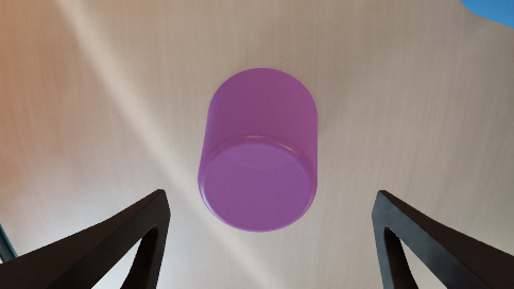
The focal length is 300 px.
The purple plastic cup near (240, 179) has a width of 5.5cm.
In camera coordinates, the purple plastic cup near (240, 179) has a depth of 13.2cm.
